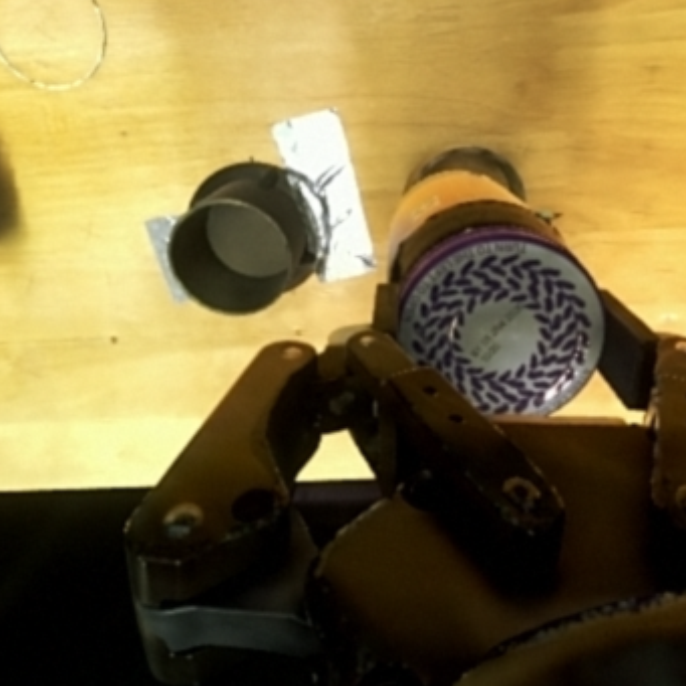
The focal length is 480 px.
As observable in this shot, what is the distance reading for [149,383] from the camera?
44.4 centimetres

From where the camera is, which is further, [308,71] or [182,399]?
[182,399]

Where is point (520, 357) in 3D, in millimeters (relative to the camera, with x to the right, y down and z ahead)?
(56, 2, 149)

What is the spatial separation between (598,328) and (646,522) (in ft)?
0.254

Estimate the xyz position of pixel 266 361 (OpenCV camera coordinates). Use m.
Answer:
(-0.016, 0.002, 0.115)

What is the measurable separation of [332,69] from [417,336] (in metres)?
0.245

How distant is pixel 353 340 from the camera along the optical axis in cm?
12.0

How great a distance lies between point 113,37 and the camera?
310 millimetres

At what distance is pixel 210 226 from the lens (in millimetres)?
365

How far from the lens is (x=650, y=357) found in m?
0.123

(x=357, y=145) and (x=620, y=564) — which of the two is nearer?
(x=620, y=564)

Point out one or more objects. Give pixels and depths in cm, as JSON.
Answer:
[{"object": "black jar holder", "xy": [234, 268], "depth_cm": 38.0}]

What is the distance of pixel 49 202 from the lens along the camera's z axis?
373mm

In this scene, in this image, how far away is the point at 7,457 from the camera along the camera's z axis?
497 mm

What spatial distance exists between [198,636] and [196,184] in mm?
329

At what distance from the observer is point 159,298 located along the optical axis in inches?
15.89

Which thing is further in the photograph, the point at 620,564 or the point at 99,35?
the point at 99,35

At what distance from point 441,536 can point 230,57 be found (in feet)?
1.102
